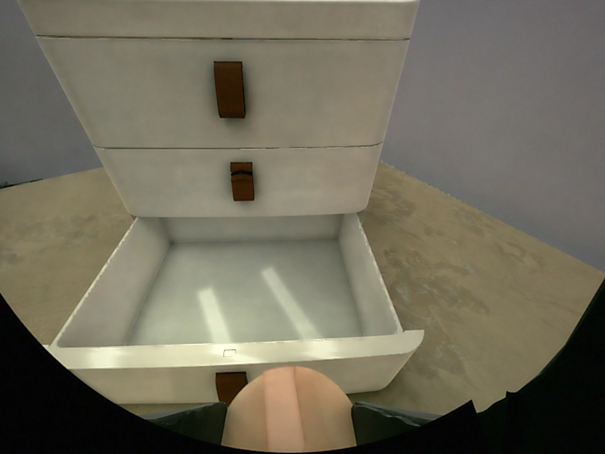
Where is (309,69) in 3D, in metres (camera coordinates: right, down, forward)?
(0.004, -0.115, 0.182)

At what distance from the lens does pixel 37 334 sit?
23.3 centimetres

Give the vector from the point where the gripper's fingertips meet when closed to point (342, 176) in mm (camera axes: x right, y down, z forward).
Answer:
(43, -121, 138)

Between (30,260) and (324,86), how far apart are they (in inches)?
16.11

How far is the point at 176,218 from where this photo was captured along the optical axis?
0.30 metres

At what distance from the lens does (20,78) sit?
401 millimetres

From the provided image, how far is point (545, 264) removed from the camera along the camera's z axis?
33.7cm

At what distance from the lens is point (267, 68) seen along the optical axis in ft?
0.58

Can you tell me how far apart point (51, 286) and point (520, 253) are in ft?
1.94

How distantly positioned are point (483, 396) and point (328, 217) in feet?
0.73

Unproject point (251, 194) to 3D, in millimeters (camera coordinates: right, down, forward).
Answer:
(-49, -31, 231)

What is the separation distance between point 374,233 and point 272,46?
27.0cm

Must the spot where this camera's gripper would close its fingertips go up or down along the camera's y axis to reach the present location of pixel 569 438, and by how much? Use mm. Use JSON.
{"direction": "up", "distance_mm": 48}

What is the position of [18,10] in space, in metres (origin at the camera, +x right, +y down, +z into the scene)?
(-0.443, -0.337, 0.364)

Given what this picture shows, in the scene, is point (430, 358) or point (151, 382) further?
point (430, 358)

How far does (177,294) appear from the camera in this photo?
0.876 ft

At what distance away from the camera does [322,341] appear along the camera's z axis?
0.555 ft

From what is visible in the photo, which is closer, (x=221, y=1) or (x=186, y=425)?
(x=186, y=425)

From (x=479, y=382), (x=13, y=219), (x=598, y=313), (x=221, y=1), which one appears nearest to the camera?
(x=598, y=313)

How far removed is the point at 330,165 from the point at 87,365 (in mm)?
232

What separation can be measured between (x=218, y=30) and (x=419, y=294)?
309 millimetres

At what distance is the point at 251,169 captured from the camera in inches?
8.76

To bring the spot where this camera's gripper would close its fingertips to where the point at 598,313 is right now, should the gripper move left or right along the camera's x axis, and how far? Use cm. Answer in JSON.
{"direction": "right", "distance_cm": 3.5}

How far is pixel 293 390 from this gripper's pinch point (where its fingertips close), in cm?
0.4

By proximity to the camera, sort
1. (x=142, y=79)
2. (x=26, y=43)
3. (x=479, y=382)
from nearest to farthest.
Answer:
(x=142, y=79) < (x=479, y=382) < (x=26, y=43)

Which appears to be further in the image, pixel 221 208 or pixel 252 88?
pixel 221 208

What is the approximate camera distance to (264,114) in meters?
0.20
